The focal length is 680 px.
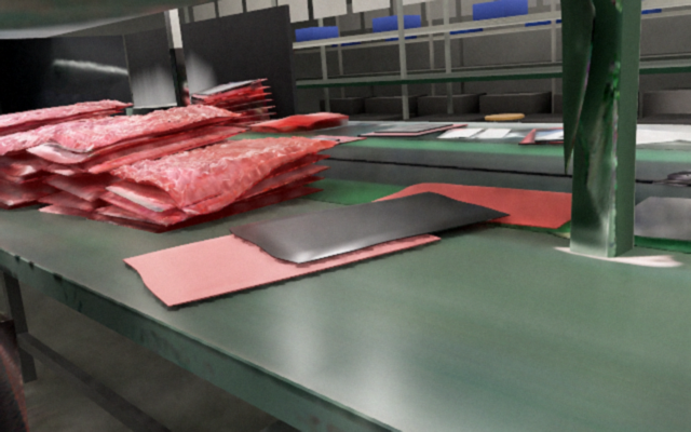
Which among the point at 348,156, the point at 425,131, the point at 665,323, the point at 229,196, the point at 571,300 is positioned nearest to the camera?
the point at 665,323

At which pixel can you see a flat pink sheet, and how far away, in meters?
(187, 270), 0.666 meters

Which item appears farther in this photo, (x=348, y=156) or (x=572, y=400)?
(x=348, y=156)

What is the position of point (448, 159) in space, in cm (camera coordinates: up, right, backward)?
(11.2, 20.4, -134.0)

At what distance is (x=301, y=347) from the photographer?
47.9 centimetres

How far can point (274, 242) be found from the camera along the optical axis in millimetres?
724

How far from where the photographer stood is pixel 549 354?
0.437 metres

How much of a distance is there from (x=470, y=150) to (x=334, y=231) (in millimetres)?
756

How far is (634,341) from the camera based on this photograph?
17.56 inches

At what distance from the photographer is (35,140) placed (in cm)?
114.2

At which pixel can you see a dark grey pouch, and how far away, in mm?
[367, 230], 742 mm

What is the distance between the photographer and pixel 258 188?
95.6cm

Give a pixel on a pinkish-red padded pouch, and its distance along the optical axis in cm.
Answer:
[179, 122], 110.3 cm

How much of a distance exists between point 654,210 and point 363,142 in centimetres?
104.9

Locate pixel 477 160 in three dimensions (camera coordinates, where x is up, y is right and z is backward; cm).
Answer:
(10.6, 25.3, -129.8)

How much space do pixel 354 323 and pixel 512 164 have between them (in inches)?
30.77

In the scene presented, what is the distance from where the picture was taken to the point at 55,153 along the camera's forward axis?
1.072m

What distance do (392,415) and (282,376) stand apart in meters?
0.089

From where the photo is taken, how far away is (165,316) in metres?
0.561

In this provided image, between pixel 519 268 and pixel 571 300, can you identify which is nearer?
pixel 571 300
